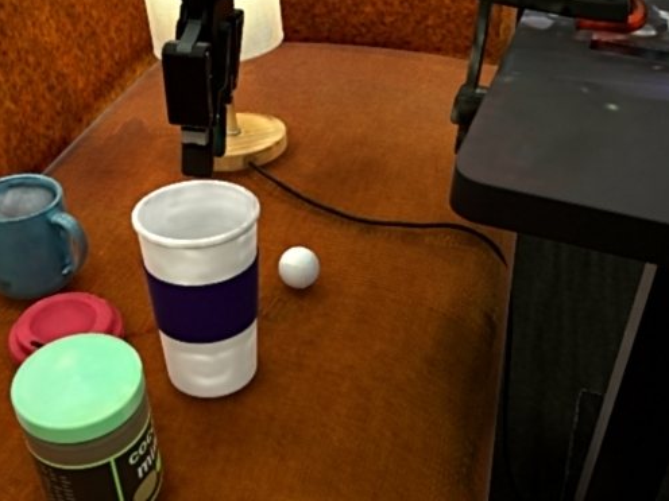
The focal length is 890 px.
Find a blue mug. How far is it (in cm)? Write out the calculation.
Position in the image: (28, 239)
Opposite edges: (16, 175), (48, 294)
Apparent size = √((48 − 16)² + (294 − 175)²) = 123 px
Physical size ≈ 11.4 cm
Distance from the camera = focal length × physical size / apparent size = 890 × 11.4 / 123 = 82.5 cm
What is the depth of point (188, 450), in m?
0.656
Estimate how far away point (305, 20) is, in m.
1.355
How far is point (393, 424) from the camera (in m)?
0.701
